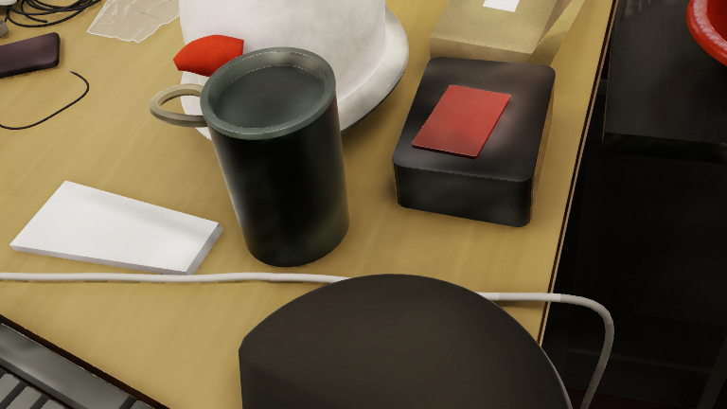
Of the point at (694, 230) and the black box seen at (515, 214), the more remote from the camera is the point at (694, 230).
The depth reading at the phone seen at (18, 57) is 28.6 in.
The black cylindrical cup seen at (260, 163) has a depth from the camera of 18.1 in.
